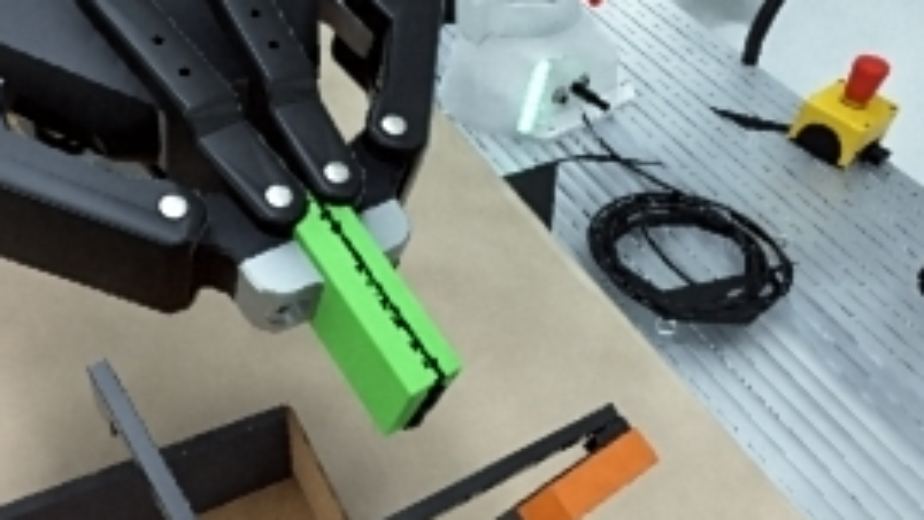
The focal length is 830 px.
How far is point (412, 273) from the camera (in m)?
0.547
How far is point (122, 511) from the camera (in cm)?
38.2
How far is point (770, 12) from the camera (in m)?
0.964
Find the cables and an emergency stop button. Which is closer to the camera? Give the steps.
Cables: at (591, 235), depth ≈ 74.6 cm
Emergency stop button: at (846, 129), depth ≈ 85.5 cm
Compare the depths: 74.6 < 85.5
Closer to the camera: cables
